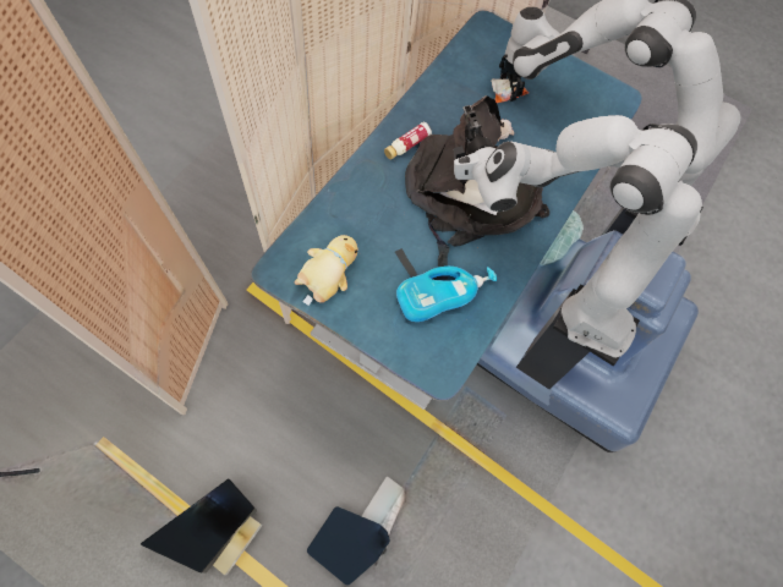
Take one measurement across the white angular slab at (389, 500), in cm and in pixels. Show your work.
Physical size ≈ 15.5 cm
Edges: (376, 522), (399, 486)
Apparent size = √((399 - 376)² + (522 - 486)²) = 43 px
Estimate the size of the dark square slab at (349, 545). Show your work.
Physical size ≈ 22.5 cm
Edges: (321, 526), (374, 562)
Apparent size = √((374 - 321)² + (562 - 526)²) = 64 px
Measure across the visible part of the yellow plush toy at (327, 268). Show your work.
Physical size ≈ 20.8 cm
Edges: (314, 298), (343, 234)
Apparent size = √((343 - 314)² + (298 - 234)²) = 70 px
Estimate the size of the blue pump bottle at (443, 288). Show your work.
Physical size ≈ 23.8 cm
Edges: (400, 305), (473, 277)
Apparent size = √((473 - 400)² + (305 - 277)²) = 78 px
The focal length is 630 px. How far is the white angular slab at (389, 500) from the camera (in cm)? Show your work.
Depth = focal length × physical size / apparent size = 630 × 15.5 / 43 = 227.1 cm
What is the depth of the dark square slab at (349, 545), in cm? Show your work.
Depth = focal length × physical size / apparent size = 630 × 22.5 / 64 = 221.5 cm
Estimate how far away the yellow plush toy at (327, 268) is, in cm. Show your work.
Depth = focal length × physical size / apparent size = 630 × 20.8 / 70 = 187.2 cm
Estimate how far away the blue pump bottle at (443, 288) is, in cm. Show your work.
Depth = focal length × physical size / apparent size = 630 × 23.8 / 78 = 192.2 cm
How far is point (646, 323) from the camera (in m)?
1.944
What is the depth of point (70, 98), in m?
1.370
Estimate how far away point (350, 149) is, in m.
2.413
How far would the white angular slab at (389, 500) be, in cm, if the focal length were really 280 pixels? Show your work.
Depth = focal length × physical size / apparent size = 280 × 15.5 / 43 = 100.9 cm
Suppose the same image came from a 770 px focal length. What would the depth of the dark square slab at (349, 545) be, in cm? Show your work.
Depth = focal length × physical size / apparent size = 770 × 22.5 / 64 = 270.7 cm
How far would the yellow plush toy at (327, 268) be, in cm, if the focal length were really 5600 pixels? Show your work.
Depth = focal length × physical size / apparent size = 5600 × 20.8 / 70 = 1664.0 cm
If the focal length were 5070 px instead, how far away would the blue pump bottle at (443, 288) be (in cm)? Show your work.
Depth = focal length × physical size / apparent size = 5070 × 23.8 / 78 = 1547.0 cm
